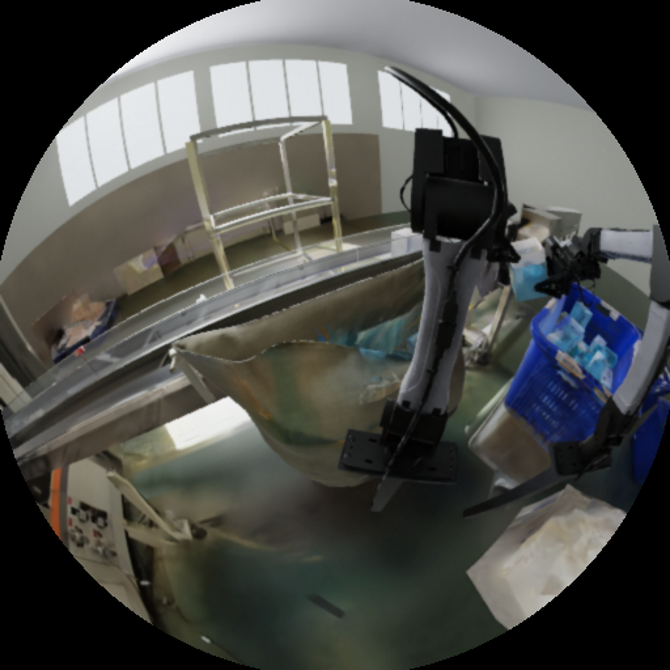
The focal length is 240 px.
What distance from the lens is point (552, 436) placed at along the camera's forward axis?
0.534 m

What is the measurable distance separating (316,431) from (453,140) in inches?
19.83

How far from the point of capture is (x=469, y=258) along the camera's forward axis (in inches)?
7.19

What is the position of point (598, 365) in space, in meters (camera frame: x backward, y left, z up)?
(-0.498, -1.031, -0.120)

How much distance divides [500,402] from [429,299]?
1.353 m

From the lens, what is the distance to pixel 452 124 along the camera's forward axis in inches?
6.18

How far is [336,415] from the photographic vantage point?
44.9 centimetres

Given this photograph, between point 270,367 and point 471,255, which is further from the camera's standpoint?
point 270,367

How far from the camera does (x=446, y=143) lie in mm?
175

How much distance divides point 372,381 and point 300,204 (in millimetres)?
1439

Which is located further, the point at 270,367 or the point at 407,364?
the point at 407,364

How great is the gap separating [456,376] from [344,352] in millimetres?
270

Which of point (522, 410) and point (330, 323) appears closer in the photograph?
point (330, 323)

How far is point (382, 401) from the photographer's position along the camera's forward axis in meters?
0.490

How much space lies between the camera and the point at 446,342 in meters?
0.210

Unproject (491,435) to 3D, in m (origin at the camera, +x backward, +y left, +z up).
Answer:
(-0.870, -0.733, -0.470)

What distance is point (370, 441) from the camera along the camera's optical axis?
38.3 centimetres
